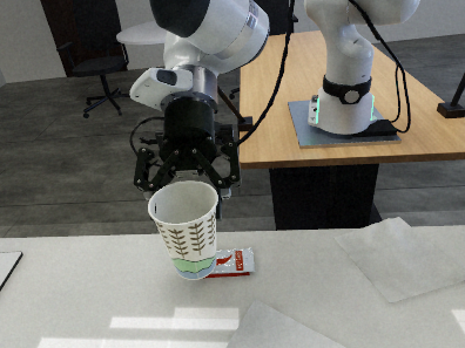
Based on the photo, the length of the patterned paper coffee cup is estimated at 13.0 cm.
The patterned paper coffee cup is roughly 7.2 cm across.
The camera sees the white packet at a depth of 49.9 cm.
